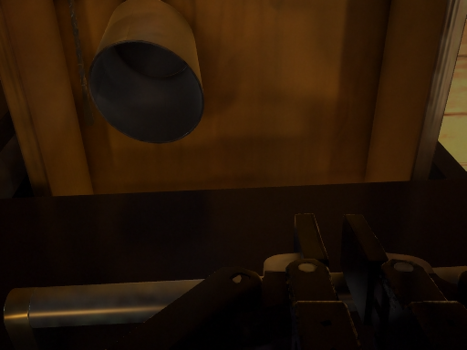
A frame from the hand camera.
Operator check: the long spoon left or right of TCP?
left
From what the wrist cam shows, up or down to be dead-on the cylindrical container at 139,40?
up
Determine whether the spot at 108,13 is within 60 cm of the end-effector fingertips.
yep
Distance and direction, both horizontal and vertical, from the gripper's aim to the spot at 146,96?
left by 10.2 cm, then up by 2.6 cm
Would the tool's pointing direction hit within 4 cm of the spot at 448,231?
nope
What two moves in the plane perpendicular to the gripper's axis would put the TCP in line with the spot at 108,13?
left by 12.9 cm, then up by 8.2 cm
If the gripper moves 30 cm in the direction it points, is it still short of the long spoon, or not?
nope
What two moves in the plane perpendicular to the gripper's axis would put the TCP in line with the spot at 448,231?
right by 7.5 cm, then down by 2.7 cm
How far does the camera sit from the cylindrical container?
roughly 26.2 cm
